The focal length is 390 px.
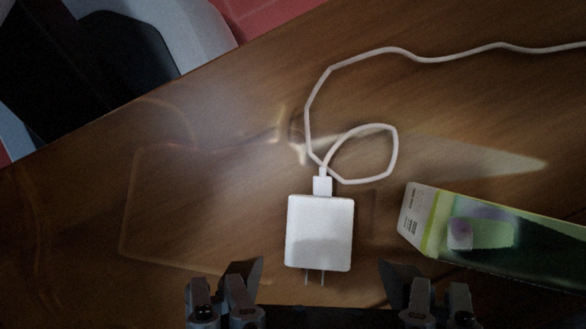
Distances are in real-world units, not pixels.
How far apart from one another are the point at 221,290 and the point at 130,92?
63.1cm

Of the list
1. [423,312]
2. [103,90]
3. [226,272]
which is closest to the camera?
[423,312]

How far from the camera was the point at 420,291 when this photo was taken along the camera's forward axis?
137mm

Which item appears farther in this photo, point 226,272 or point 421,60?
point 421,60

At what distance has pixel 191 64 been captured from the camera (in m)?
0.726

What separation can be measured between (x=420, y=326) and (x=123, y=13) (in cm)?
78.4

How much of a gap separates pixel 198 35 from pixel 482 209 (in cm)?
63.9

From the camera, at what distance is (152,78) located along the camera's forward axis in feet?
2.379

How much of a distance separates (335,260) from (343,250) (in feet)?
0.034

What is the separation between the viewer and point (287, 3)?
1.006 metres

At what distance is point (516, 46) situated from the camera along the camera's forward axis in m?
0.294

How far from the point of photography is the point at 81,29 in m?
0.627

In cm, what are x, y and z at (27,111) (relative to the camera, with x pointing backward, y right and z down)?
(-57.5, -39.4, -7.9)

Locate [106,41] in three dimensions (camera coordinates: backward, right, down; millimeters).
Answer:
(-726, -349, -231)

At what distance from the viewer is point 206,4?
2.602ft

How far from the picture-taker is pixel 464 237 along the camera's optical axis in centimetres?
22.7

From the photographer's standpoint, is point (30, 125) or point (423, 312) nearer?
point (423, 312)
